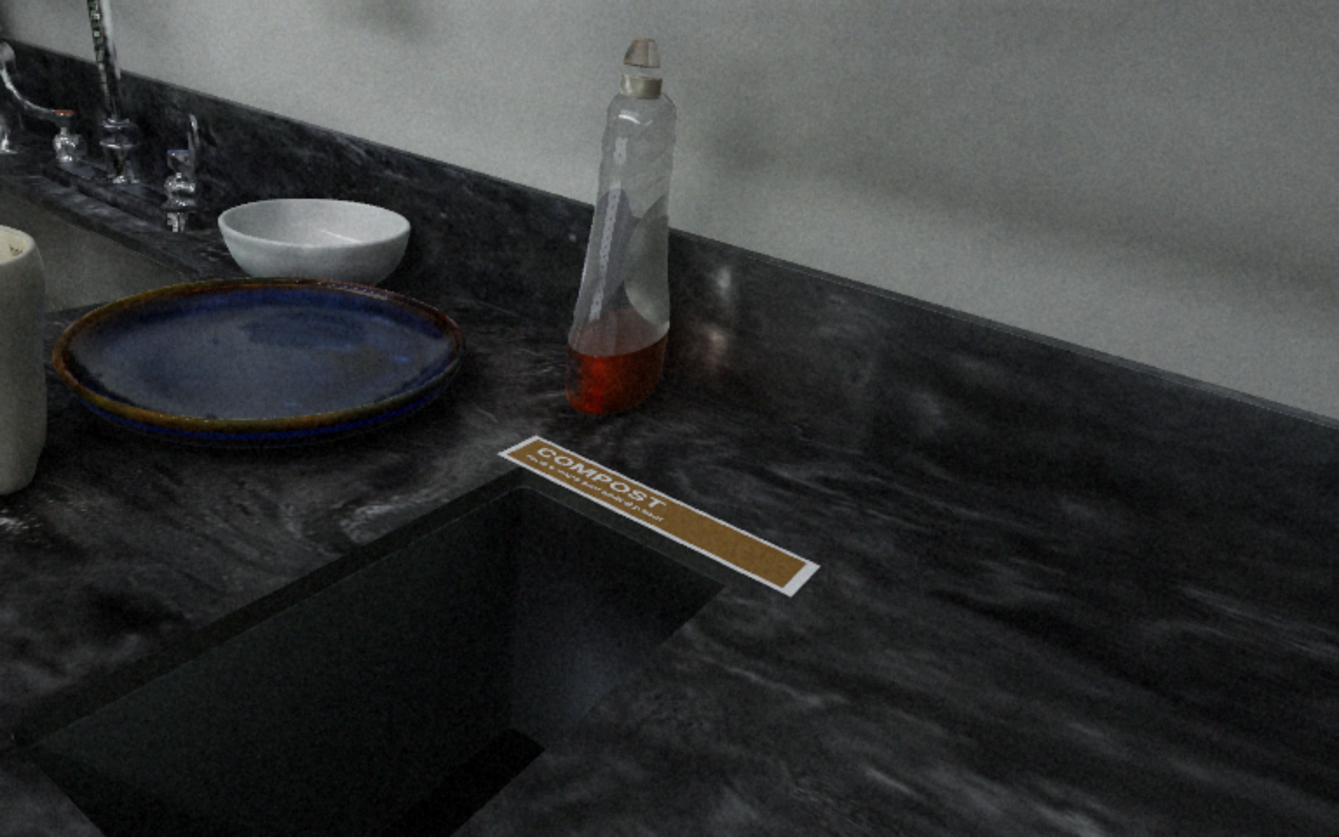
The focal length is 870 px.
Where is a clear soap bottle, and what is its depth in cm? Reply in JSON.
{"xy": [612, 286], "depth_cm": 51.8}
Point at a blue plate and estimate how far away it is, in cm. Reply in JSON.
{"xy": [213, 363], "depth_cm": 52.6}
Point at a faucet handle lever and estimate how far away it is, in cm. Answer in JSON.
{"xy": [21, 105], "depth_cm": 88.8}
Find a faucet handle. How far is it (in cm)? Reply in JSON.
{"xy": [192, 171], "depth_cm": 72.2}
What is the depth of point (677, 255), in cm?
59.1
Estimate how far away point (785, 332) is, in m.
0.563
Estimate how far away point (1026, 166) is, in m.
0.465
